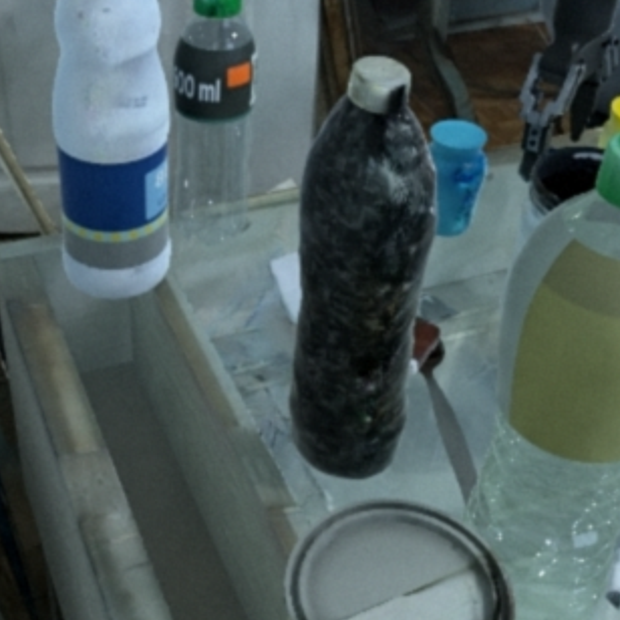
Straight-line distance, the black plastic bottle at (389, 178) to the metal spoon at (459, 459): 22.6 cm.
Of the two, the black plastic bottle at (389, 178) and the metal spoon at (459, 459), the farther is the metal spoon.
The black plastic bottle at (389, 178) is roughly 6.7 cm across.
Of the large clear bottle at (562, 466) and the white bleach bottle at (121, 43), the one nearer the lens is the large clear bottle.
